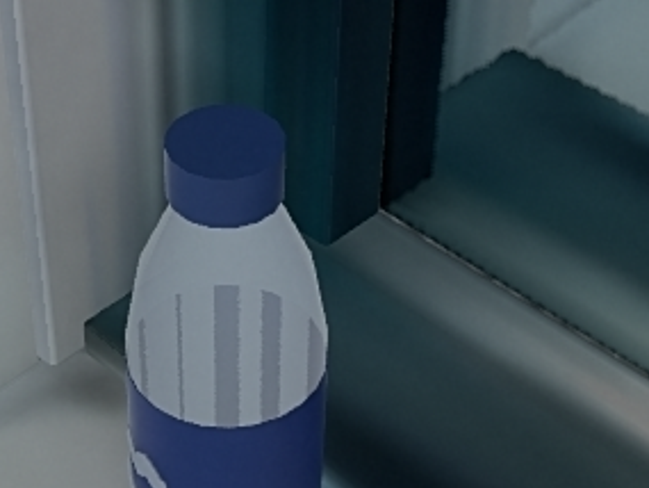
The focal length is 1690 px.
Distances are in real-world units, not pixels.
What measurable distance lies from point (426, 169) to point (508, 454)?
12.6cm

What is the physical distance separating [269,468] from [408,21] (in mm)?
222

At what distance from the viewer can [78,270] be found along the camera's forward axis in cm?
63.6

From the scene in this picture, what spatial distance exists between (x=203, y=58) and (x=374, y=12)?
0.216 ft

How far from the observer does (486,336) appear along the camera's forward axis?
654 mm

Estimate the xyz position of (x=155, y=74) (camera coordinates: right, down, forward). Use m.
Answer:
(-0.062, -0.062, 0.614)

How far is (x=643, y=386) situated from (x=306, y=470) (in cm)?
18.7

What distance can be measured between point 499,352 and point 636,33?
142mm

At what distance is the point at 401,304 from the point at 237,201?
244 mm

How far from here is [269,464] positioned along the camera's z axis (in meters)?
0.481

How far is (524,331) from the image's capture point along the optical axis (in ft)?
2.155

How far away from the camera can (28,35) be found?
0.554 meters

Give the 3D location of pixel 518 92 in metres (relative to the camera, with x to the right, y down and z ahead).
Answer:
(0.070, -0.055, 0.619)

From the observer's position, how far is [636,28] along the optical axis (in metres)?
0.565

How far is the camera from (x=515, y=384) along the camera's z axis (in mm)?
636

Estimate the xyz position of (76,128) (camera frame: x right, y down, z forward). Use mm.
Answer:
(-88, -41, 596)

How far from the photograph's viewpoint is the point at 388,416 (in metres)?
0.621

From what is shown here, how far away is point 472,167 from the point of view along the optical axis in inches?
25.82
